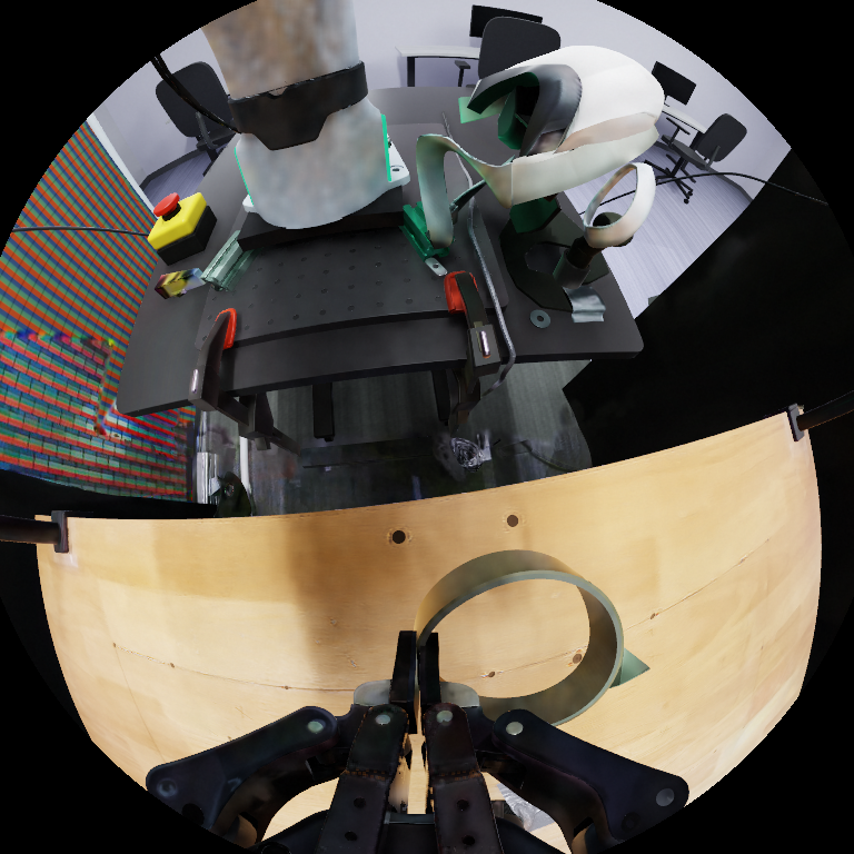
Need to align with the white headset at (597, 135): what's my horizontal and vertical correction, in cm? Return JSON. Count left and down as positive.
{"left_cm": -10.1, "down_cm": -25.3}
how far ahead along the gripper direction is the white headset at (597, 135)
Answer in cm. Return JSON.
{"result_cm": 2.0}
